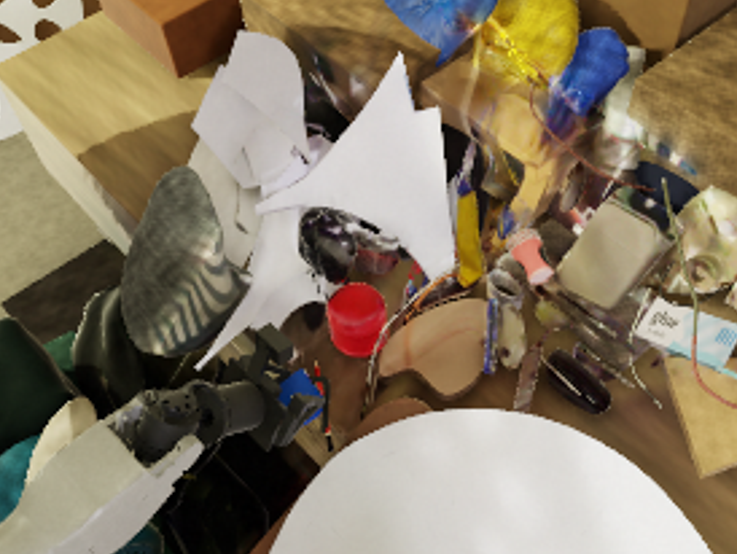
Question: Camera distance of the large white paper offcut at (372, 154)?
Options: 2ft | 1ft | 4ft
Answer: 4ft

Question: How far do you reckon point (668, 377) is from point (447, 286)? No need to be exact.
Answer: 1ft

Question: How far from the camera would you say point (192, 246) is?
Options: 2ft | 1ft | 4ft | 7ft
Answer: 4ft

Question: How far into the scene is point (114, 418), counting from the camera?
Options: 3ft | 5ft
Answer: 3ft

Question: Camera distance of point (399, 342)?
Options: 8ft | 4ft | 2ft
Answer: 4ft

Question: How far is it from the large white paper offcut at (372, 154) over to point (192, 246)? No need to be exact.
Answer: 1ft

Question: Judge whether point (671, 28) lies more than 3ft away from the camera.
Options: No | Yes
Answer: Yes

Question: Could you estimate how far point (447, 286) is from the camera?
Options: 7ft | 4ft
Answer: 4ft

